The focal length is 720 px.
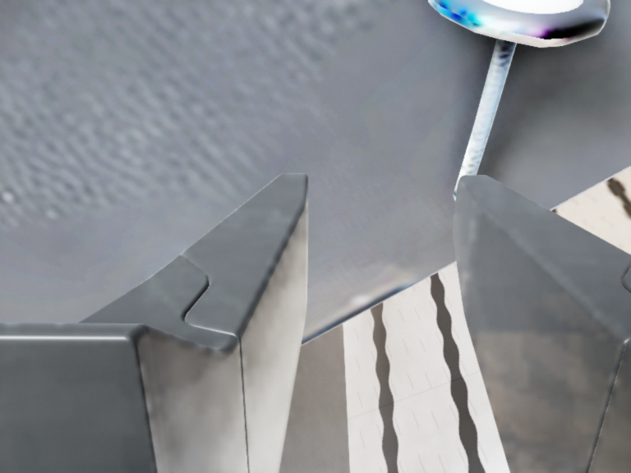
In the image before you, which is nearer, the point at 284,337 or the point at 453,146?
the point at 284,337

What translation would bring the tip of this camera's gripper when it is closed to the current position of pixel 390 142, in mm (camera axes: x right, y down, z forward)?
(7, -17, 53)

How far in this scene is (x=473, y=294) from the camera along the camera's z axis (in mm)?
98

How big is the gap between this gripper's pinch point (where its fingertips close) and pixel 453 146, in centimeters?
6.0

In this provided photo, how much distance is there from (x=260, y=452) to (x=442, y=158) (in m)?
0.106

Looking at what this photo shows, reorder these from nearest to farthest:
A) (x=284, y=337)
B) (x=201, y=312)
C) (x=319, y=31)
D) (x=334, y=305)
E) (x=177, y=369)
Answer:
(x=177, y=369) < (x=201, y=312) < (x=284, y=337) < (x=319, y=31) < (x=334, y=305)

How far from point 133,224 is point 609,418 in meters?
0.134

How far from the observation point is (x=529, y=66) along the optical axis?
15.5 cm

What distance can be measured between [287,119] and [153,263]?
0.052 m

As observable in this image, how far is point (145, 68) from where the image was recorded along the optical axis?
0.156 meters

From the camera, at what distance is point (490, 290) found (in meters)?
0.091

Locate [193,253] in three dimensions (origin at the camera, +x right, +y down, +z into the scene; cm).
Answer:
(-1.3, 0.2, 7.7)

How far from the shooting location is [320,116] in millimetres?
161

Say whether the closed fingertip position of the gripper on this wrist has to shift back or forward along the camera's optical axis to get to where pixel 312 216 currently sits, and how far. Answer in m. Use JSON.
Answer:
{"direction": "forward", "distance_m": 0.063}

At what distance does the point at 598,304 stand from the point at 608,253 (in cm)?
1.4

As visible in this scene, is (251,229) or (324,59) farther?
(324,59)

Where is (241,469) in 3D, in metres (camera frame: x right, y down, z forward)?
(-0.007, 0.021, 0.065)

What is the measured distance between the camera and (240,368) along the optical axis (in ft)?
0.202

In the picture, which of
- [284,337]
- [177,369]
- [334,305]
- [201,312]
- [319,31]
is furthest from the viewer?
[334,305]

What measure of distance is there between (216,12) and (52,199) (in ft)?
0.200

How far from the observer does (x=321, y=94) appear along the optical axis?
15.9 cm

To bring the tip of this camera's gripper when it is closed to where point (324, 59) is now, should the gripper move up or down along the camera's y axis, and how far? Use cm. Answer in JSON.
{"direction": "up", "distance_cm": 3.3}

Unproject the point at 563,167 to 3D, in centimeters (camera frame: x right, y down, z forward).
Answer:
(5.8, -1.6, 16.9)

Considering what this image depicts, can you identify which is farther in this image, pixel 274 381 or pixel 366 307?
pixel 366 307

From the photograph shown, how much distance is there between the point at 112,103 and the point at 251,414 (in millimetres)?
110

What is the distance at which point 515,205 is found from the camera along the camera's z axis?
0.304ft

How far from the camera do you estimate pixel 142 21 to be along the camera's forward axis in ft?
0.493
